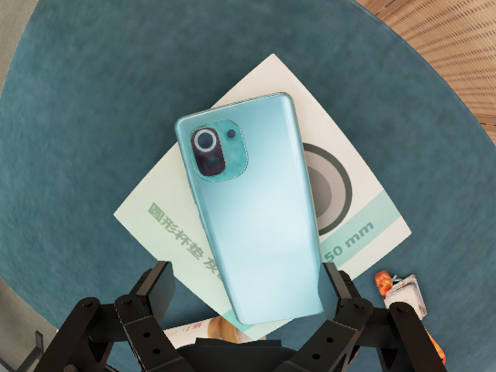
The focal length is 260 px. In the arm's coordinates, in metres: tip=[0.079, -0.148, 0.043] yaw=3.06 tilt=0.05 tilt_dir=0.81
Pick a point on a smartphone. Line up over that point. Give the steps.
Smartphone: at (269, 210)
Spot straight below the gripper: (248, 252)
Offset right in the image ~ 0.013 m
Offset up in the image ~ 0.031 m
Image right, in the arm's axes = (cos(yaw), sin(yaw)) = (cos(3.06), sin(3.06)) = (-0.997, 0.082)
Image up, in the arm's axes = (-sin(yaw), cos(yaw)) = (-0.082, -0.997)
Move = offset right * image right + offset up * image up = 0.013 * (-0.997, 0.082) + 0.031 * (-0.082, -0.997) = (-0.016, -0.030) m
Goal = tip + move = (0.079, -0.148) + (-0.016, -0.030) = (0.063, -0.178) m
Distance to move = sqrt((-0.016)**2 + (-0.030)**2) = 0.034 m
Lined up to begin with (within 0.02 m)? 0.034 >= 0.02, so no
